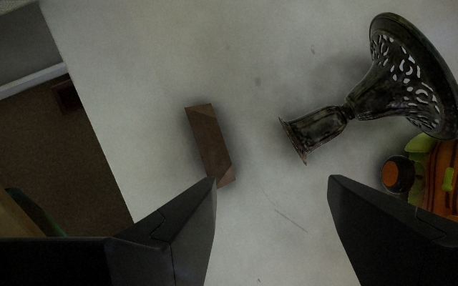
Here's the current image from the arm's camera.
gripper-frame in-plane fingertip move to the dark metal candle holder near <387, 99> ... 8.0 centimeters to the right, 1.9 centimeters up
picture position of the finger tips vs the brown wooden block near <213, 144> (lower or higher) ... lower
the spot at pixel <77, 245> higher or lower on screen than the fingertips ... lower
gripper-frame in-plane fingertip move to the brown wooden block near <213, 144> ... 3.1 centimeters to the left, 1.7 centimeters down
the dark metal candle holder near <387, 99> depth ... 18.2 centimeters
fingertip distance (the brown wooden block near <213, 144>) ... 10.1 centimeters
